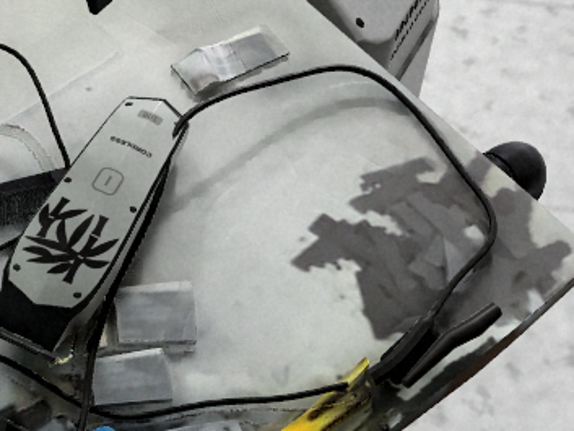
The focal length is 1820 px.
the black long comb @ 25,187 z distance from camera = 34.1 in
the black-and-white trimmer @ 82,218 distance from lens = 32.2 in
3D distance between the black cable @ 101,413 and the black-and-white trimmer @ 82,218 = 3.5 in
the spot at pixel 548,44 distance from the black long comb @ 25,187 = 60.5 in
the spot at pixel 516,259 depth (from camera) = 34.5 in
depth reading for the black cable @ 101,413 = 31.3 in
